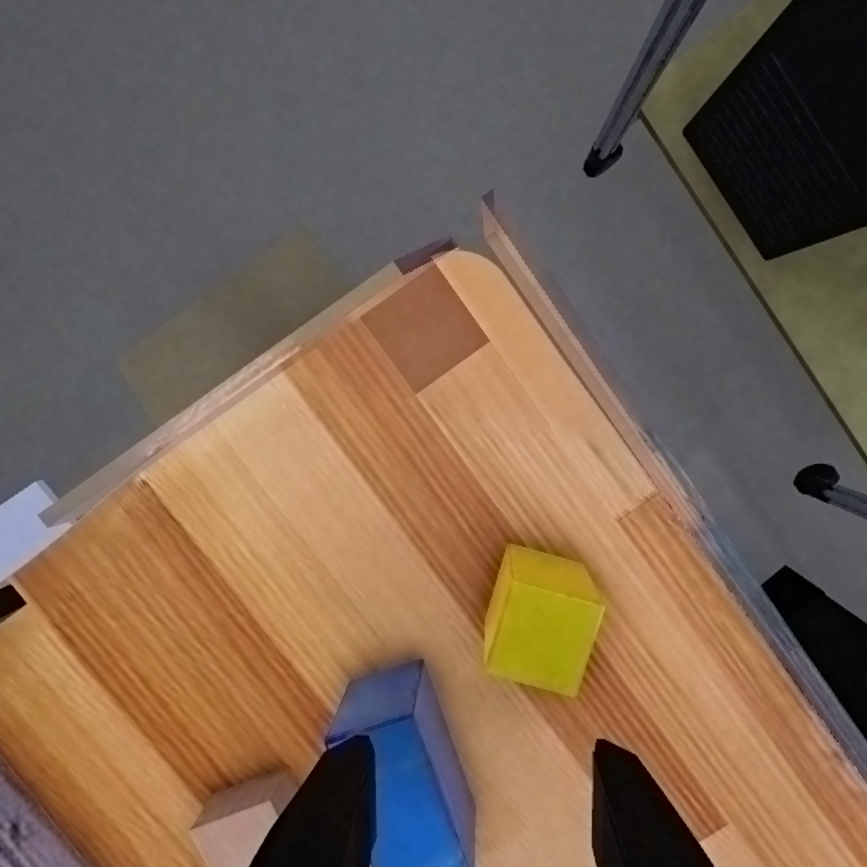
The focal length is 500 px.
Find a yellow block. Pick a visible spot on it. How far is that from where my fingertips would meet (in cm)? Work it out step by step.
Where the fingertips would meet: pixel (483, 781), depth ≈ 12.2 cm
Yellow block: pixel (543, 600), depth ≈ 14.1 cm
Forward = object depth − fingertip depth = 14.1 − 12.2 = 1.9 cm
Right of the fingertips ≈ 1.7 cm
Down from the fingertips ≈ -3.7 cm
Distance = √(forward² + right² + down²) = √(1.9² + 1.7² + (-3.7)²) = 4.5 cm
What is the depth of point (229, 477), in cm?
16.9
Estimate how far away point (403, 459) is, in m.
0.168
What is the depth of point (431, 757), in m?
0.150
